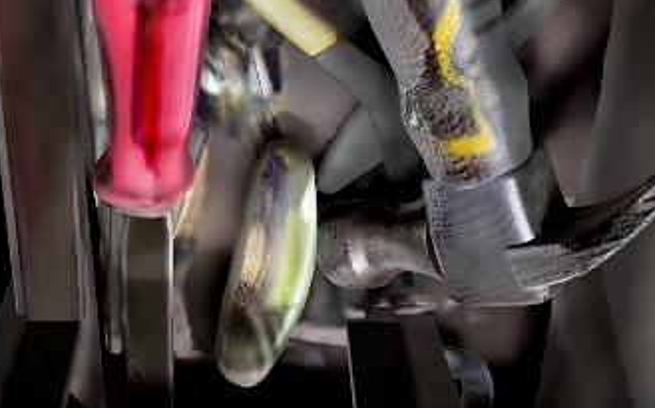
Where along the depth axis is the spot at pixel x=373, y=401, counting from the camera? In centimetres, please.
about 13 centimetres
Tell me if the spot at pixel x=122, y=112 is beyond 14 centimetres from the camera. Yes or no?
yes
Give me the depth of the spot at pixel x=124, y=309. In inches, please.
about 12 inches
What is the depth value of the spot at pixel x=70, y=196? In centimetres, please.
about 29 centimetres
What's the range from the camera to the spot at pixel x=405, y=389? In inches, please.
about 5 inches
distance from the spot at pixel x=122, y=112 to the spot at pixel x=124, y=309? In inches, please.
about 3 inches
